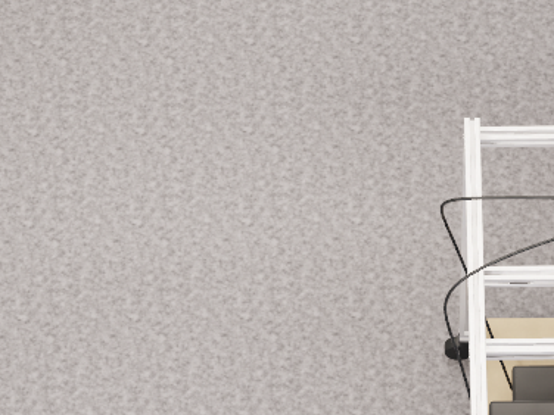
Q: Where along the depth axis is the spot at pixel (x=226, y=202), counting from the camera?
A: The depth is 5.26 metres.
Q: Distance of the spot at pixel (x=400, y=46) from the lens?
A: Roughly 5.40 metres.
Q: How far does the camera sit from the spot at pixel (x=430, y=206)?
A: The spot at pixel (x=430, y=206) sits about 5.25 metres away.
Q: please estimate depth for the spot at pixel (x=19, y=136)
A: About 5.34 metres from the camera.
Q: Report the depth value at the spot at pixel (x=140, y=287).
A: It's 5.19 metres away.
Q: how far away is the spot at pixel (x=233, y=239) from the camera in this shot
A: It's about 5.23 metres away.
